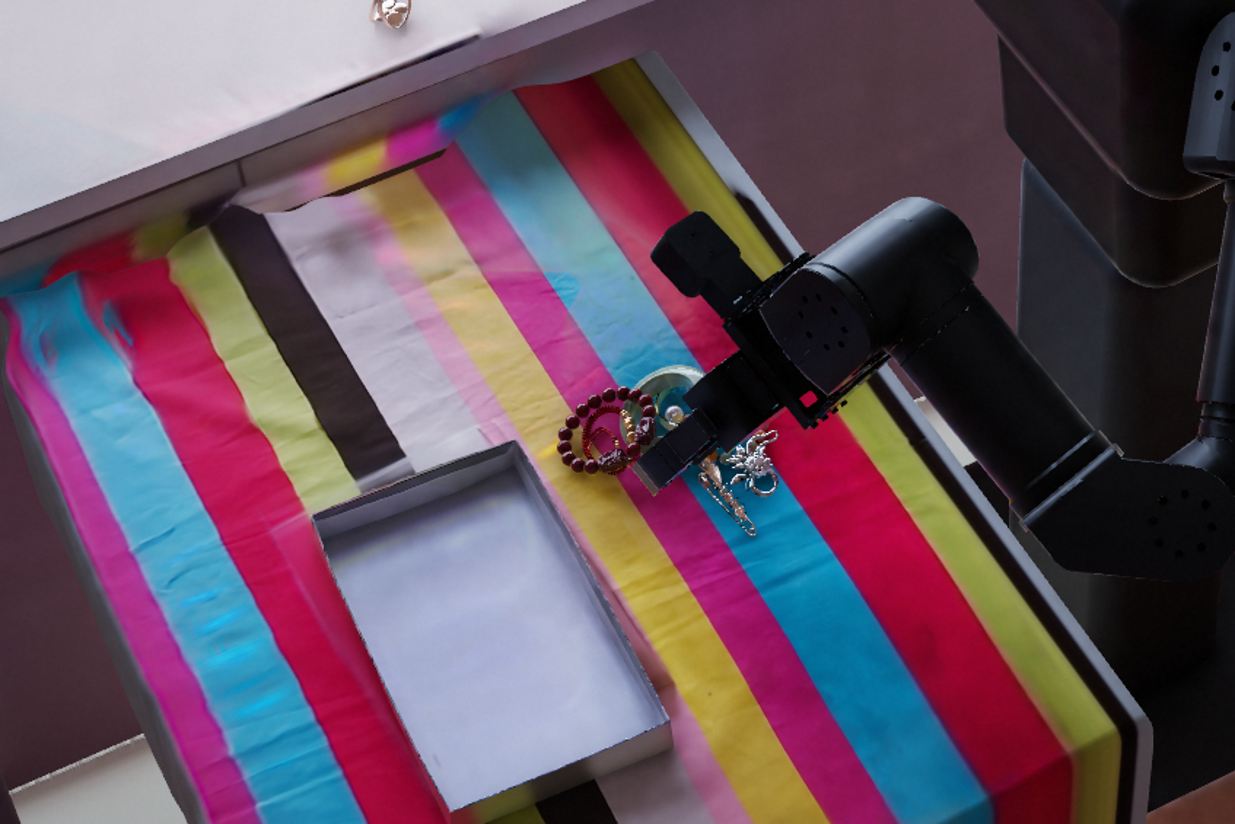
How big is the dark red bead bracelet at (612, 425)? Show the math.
Real size ≈ 8.7 cm
Opposite edges: (563, 463), (651, 397)
Size in pixels = sqrt((651 - 563)^2 + (463 - 397)^2) = 110 px
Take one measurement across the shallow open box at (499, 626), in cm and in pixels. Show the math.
Real size ≈ 18.0 cm
Opposite edges: (380, 683), (597, 581)
Size in pixels = sqrt((597 - 380)^2 + (683 - 581)^2) = 240 px
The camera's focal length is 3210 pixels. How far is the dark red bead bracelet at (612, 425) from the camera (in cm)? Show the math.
Distance from the camera = focal length * real size / size in pixels = 3210 * 8.7 / 110 = 253.9 cm
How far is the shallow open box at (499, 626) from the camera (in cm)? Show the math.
Distance from the camera = focal length * real size / size in pixels = 3210 * 18.0 / 240 = 240.8 cm
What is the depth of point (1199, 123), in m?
2.14
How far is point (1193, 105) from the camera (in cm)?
214.7
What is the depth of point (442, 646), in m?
2.43
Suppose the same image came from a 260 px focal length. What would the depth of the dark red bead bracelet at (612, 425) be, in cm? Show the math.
Distance from the camera = focal length * real size / size in pixels = 260 * 8.7 / 110 = 20.6 cm
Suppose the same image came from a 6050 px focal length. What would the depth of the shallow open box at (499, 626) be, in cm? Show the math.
Distance from the camera = focal length * real size / size in pixels = 6050 * 18.0 / 240 = 453.8 cm
